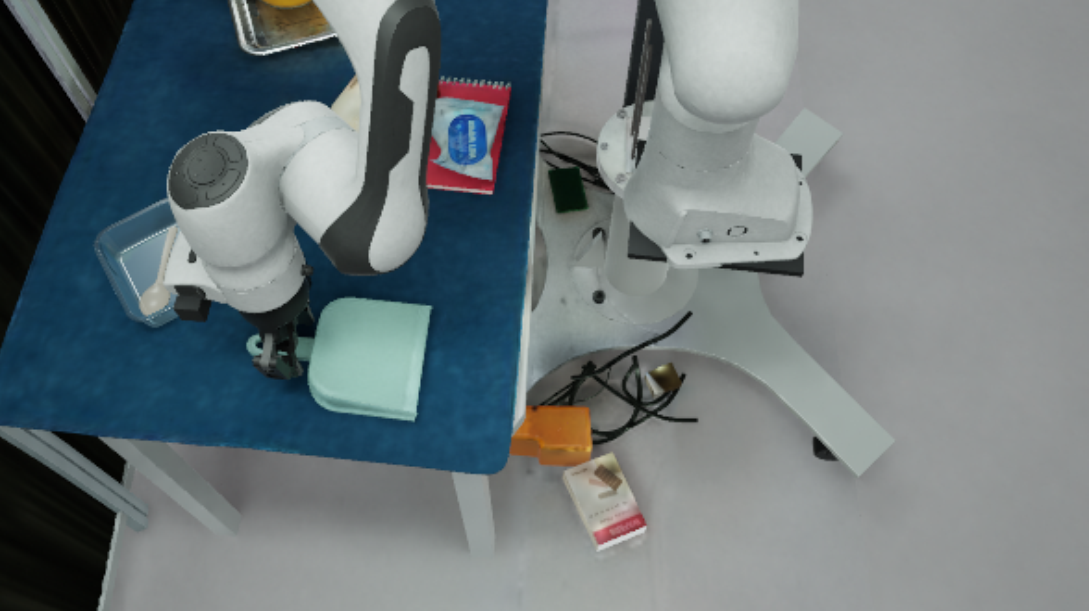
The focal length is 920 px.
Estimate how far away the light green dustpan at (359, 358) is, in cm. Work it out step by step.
Physical size ≈ 13.3 cm
Opposite edges: (353, 412), (367, 300)
Apparent size = sqrt((367 - 353)^2 + (412 - 300)^2) = 113 px
Depth = focal length * physical size / apparent size = 920 * 13.3 / 113 = 108.3 cm
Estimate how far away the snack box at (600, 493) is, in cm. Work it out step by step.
Physical size ≈ 14.8 cm
Opposite edges: (586, 463), (622, 540)
Apparent size = sqrt((622 - 586)^2 + (540 - 463)^2) = 85 px
Depth = focal length * physical size / apparent size = 920 * 14.8 / 85 = 160.2 cm
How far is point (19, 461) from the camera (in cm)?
128.2
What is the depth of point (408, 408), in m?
1.00
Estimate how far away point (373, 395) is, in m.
1.01
